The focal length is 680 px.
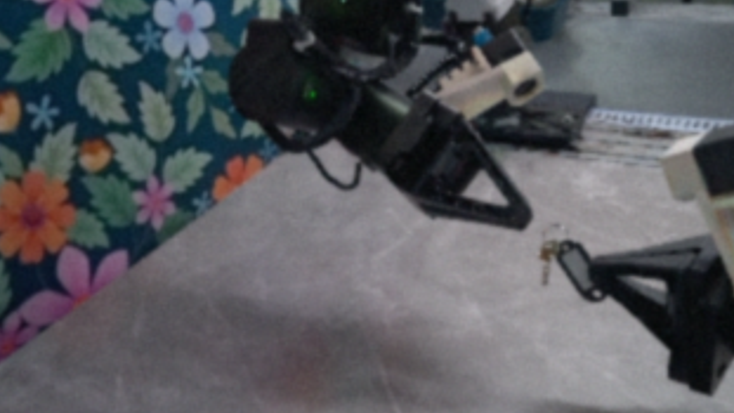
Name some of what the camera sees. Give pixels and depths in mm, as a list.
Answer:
- black key tag (567, 263): 461 mm

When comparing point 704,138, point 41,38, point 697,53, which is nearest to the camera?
point 704,138

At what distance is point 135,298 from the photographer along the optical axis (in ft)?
2.204

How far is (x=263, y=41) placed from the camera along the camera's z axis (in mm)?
475

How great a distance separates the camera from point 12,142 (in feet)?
2.261

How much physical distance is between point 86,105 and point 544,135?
0.493m

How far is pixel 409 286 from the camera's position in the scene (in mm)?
612

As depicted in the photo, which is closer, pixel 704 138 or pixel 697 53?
pixel 704 138

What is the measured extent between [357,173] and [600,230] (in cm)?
25.5

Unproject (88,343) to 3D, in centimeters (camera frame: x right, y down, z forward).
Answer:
(-23.9, 11.9, 62.5)

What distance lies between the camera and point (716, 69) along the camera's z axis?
0.917 m

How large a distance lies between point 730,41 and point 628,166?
17.24 inches

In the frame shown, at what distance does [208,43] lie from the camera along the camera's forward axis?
2.858 feet

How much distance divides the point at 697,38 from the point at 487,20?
0.502 metres

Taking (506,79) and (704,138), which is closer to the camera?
(704,138)

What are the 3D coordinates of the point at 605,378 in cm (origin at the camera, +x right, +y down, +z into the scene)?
(17.3, 12.5, 47.6)

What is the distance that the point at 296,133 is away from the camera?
99.4 cm

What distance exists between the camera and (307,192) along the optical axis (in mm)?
796
